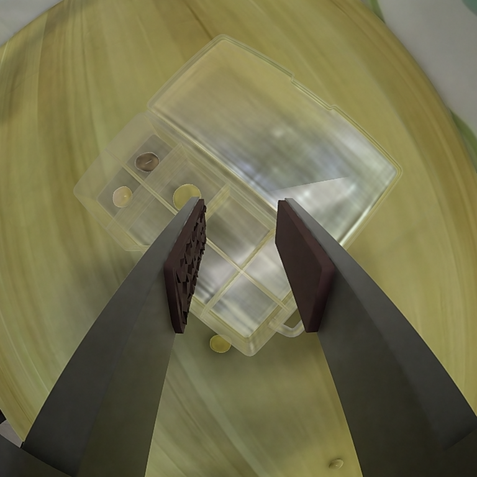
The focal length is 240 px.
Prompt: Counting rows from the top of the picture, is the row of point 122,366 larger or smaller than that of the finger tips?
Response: The row number is larger for point 122,366.

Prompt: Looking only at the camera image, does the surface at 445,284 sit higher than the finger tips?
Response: No.

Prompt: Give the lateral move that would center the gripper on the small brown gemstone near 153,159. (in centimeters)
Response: 5.3 cm left, roughly.

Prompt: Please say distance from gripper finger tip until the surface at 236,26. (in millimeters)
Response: 188 mm.

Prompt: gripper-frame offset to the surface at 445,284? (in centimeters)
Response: Shift 17.6 cm right, 6.3 cm down and 2.3 cm forward.

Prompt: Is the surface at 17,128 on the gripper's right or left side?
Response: Left!

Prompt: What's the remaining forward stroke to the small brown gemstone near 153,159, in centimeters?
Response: That'd be 5.0 cm.

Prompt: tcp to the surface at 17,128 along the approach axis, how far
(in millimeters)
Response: Estimated 83 mm.

